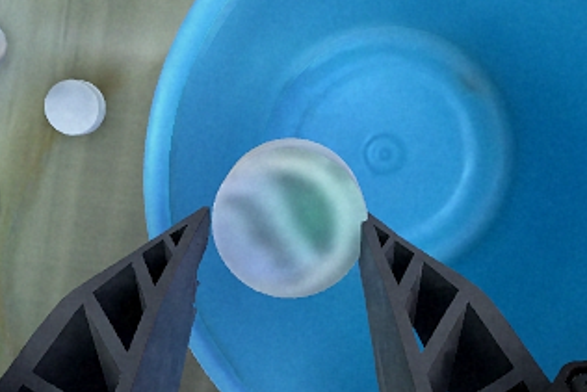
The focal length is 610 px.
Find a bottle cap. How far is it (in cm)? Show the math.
Pixel: (275, 218)
Edges: (273, 297), (304, 139)
Size in the image = √((304 - 273)² + (297 - 139)²) = 161 px
Actual size ≈ 3.4 cm
Distance = focal length × actual size / size in the image = 610 × 3.4 / 161 = 12.9 cm
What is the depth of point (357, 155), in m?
0.367
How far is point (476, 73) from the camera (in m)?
0.363
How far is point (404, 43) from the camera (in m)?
0.363
